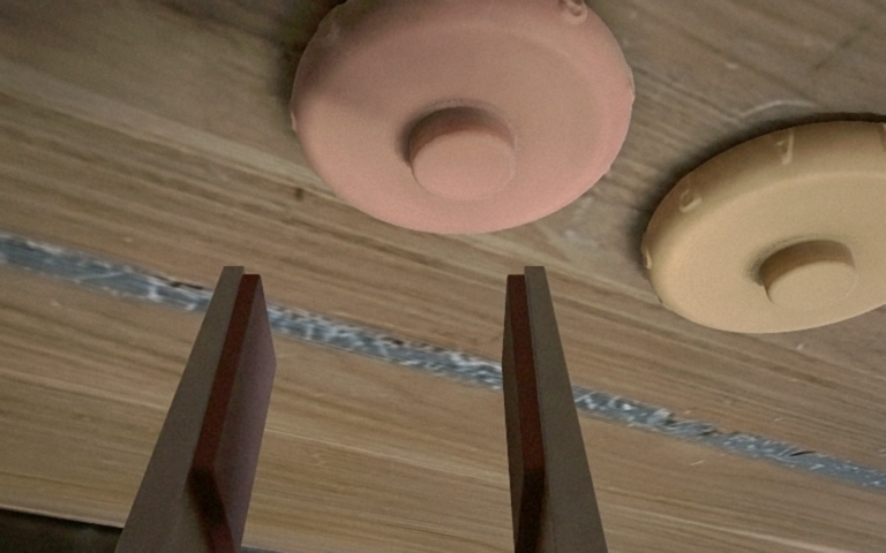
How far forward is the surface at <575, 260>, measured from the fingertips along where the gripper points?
11.0 cm

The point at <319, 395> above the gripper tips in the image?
no

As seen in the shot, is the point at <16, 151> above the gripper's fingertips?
yes

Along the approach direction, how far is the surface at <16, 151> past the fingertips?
9.4 cm

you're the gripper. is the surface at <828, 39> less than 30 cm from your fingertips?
yes

